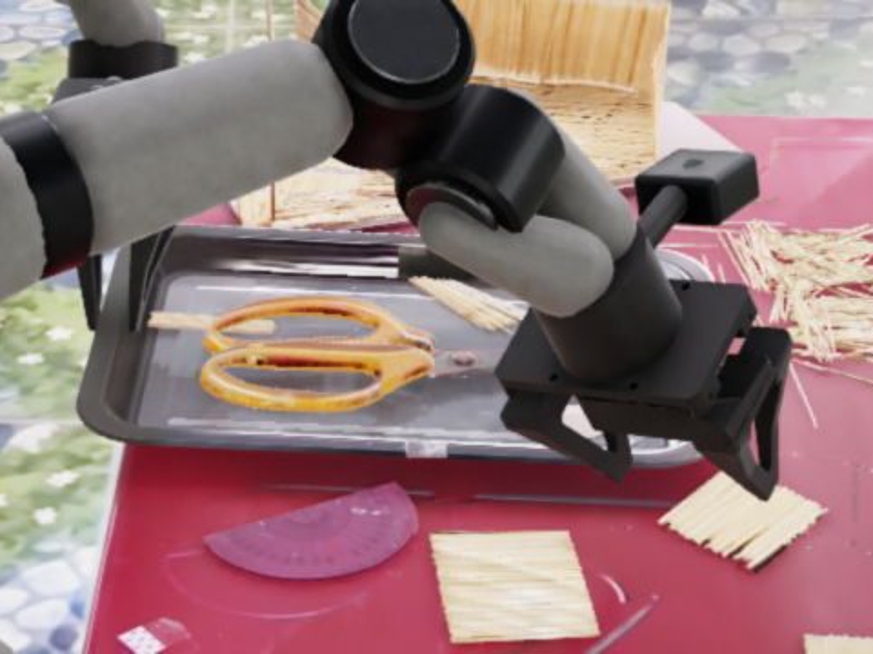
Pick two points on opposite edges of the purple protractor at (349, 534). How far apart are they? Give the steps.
True size ≈ 9.4 cm
Endpoints: (234, 568), (418, 515)
Size in pixels = √((418 - 234)² + (568 - 515)²) = 191 px
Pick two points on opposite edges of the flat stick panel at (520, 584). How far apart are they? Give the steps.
True size ≈ 6.6 cm
Endpoints: (440, 588), (585, 581)
Size in pixels = √((585 - 440)² + (588 - 581)²) = 145 px
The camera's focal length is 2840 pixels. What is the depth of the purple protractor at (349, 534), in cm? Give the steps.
Depth = focal length × true size / size in pixels = 2840 × 9.4 / 191 = 139.8 cm
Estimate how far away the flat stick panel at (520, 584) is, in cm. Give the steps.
Depth = focal length × true size / size in pixels = 2840 × 6.6 / 145 = 129.3 cm
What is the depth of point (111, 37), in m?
1.429
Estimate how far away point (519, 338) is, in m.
1.247
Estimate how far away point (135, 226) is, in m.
1.088
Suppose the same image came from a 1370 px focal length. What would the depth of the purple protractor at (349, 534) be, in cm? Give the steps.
Depth = focal length × true size / size in pixels = 1370 × 9.4 / 191 = 67.4 cm
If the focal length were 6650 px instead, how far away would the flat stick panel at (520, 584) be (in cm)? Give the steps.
Depth = focal length × true size / size in pixels = 6650 × 6.6 / 145 = 302.7 cm
